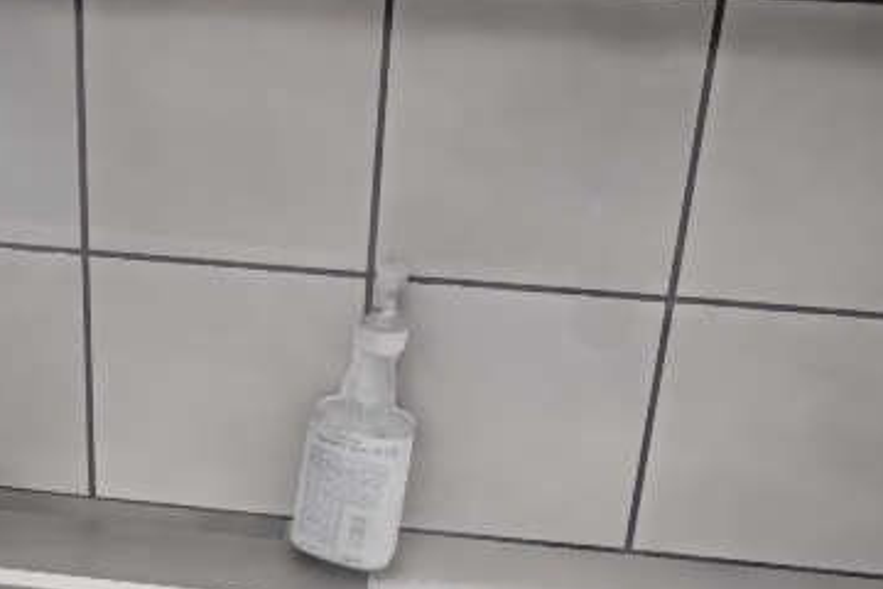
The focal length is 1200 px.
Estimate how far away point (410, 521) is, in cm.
89.1
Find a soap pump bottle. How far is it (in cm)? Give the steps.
Location: (359, 418)
Endpoints: (304, 450), (406, 467)
Size in pixels = √((406 - 304)² + (467 - 450)²) = 103 px
True size ≈ 7.2 cm
Distance = focal length · true size / size in pixels = 1200 · 7.2 / 103 = 83.9 cm
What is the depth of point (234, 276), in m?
0.835
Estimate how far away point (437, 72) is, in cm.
76.5
